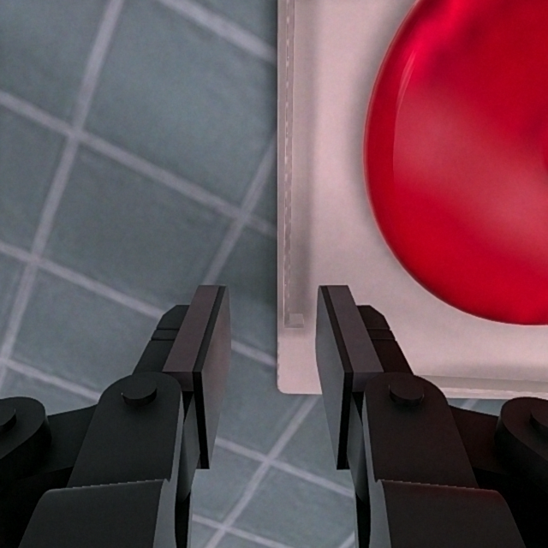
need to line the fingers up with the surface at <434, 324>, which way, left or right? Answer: Hmm, right.
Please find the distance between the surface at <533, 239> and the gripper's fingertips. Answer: roughly 0.067 m
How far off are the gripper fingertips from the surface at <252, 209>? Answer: Around 0.036 m, I'd say.
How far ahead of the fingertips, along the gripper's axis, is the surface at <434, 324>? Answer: The surface at <434, 324>: 0.023 m.
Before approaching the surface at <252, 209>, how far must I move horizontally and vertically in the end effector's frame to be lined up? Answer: Move 0.006 m left and 0.023 m up.
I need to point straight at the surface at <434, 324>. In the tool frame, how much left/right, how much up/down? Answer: Move the gripper 0.048 m right and 0.012 m down.
